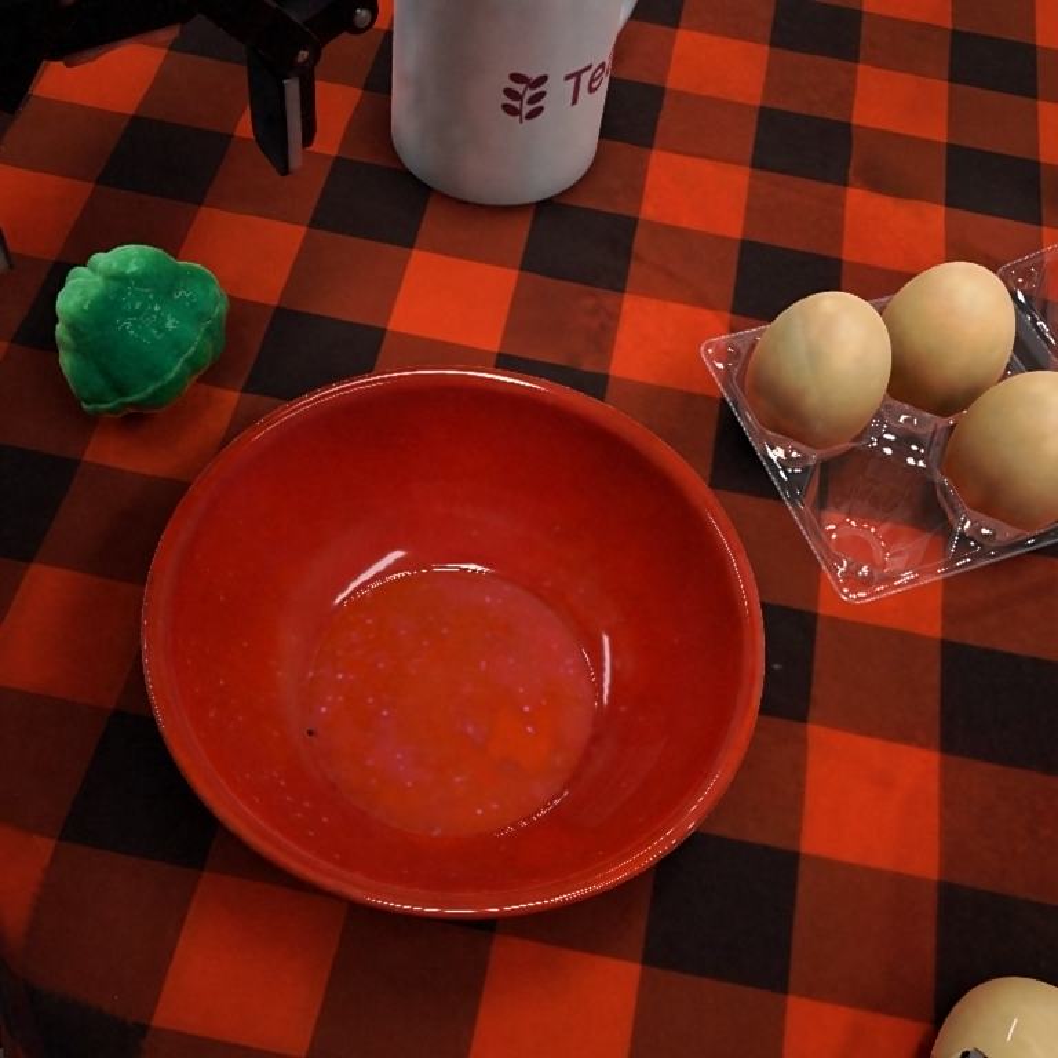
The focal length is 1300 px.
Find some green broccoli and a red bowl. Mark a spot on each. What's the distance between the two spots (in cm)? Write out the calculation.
Green broccoli: pixel (175, 320), depth ≈ 39.8 cm
Red bowl: pixel (429, 623), depth ≈ 39.8 cm
Difference across the image ≈ 12.1 cm
Depth difference = 39.8 − 39.8 = 0.0 cm
Total distance = √(difference across the image² + depth difference²) = √(12.1² + 0.0²) = 12.1 cm
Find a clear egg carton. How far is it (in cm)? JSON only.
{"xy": [864, 522], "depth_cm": 43.6}
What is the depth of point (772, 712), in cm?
39.6
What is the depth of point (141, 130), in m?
0.503
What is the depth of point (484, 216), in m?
0.497
